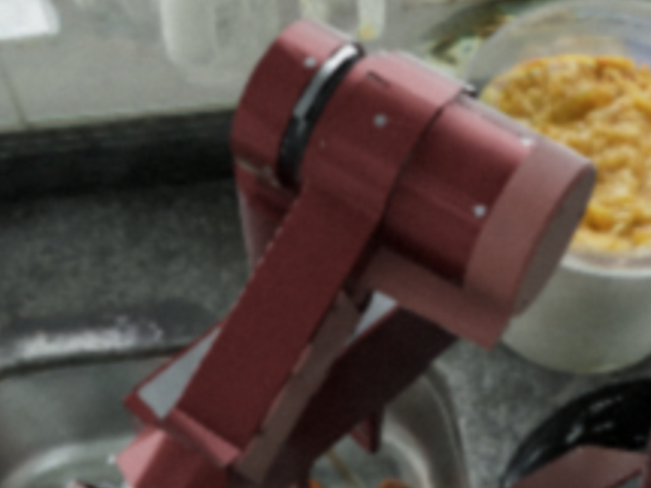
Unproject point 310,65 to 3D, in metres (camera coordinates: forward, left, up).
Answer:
(0.436, 0.004, 0.053)

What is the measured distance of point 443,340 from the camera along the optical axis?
647 mm

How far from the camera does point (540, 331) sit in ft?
3.42

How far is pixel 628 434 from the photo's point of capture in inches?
37.45

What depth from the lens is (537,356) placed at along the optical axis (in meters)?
1.07

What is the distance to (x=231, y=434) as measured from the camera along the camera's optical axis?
1.372 ft

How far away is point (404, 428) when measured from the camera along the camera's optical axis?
3.896 ft

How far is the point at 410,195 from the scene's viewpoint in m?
0.42

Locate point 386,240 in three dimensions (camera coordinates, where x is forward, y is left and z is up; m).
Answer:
(0.436, -0.018, 0.001)

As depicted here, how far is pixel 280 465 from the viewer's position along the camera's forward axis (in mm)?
604

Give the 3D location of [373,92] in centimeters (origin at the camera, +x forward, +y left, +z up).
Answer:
(42.5, -1.5, 4.4)

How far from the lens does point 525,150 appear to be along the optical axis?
0.42m

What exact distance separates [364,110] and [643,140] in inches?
22.09
